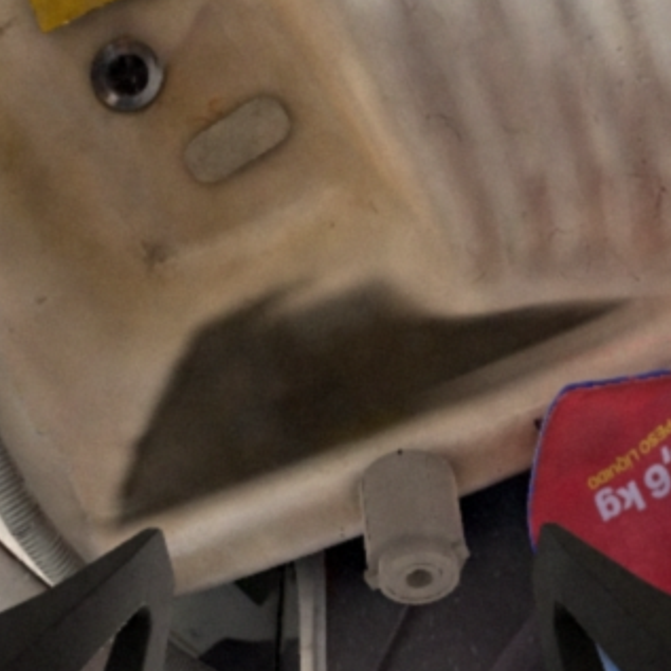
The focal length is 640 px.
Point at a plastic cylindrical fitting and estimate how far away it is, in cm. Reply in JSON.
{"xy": [424, 570], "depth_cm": 27.0}
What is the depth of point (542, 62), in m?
0.266
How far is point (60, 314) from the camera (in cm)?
41.5
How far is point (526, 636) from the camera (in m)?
0.272
